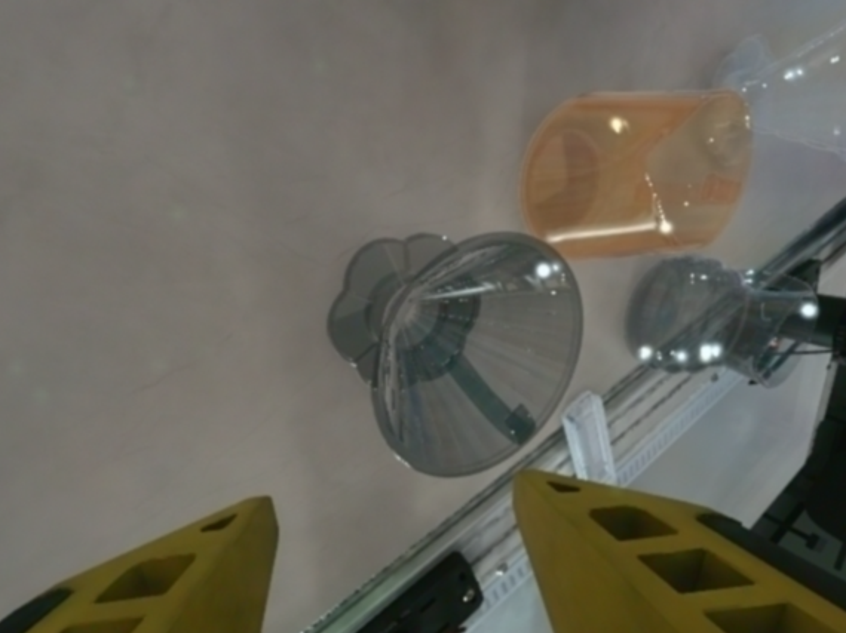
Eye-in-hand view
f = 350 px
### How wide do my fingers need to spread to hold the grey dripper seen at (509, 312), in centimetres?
Looks like 12.0 cm.

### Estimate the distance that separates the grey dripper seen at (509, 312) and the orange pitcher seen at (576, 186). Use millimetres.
Close to 77 mm.

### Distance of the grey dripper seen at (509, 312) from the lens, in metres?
Around 0.179 m.

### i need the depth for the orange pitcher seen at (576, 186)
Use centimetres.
Roughly 18.6 cm.

